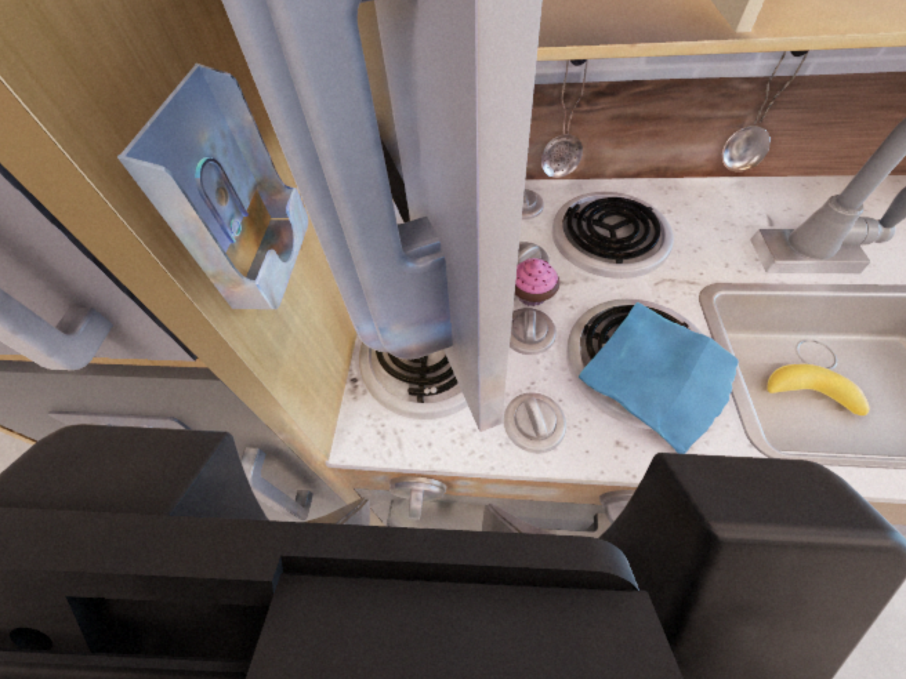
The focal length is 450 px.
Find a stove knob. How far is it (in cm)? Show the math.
Position in the image: (529, 414)
Edges: (520, 404), (550, 434)
Size in pixels = √((550 − 520)² + (434 − 404)²) = 42 px
Physical size ≈ 3.5 cm
Distance = focal length × physical size ÷ size in pixels = 450 × 3.5 ÷ 42 = 37.5 cm
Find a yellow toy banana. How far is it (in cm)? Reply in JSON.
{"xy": [805, 377], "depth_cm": 44.6}
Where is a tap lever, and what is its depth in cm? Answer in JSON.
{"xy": [899, 204], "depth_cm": 41.9}
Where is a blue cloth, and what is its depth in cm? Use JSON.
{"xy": [691, 377], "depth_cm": 37.8}
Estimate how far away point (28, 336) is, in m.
0.18
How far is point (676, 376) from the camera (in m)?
0.38
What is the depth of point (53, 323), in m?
0.23
